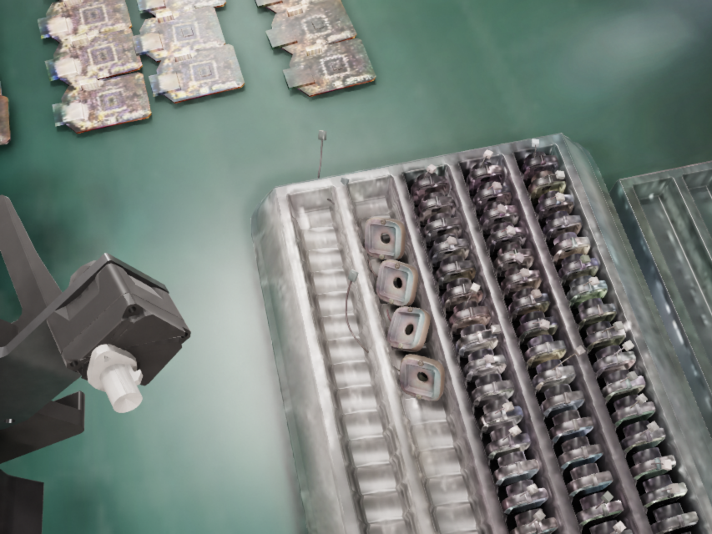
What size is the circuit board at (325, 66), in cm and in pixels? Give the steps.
Real size ~ 6.2 cm
Endpoints: (284, 77), (367, 56)
Apparent size = sqrt((367 - 284)**2 + (77 - 56)**2) = 86 px
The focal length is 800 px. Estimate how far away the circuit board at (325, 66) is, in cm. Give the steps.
Distance = focal length * real size / apparent size = 800 * 6.2 / 86 = 57.7 cm
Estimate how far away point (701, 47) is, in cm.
60.1
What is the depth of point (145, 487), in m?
0.436
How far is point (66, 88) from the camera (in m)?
0.551
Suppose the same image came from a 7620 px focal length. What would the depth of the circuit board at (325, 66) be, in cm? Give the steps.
Distance = focal length * real size / apparent size = 7620 * 6.2 / 86 = 549.3 cm
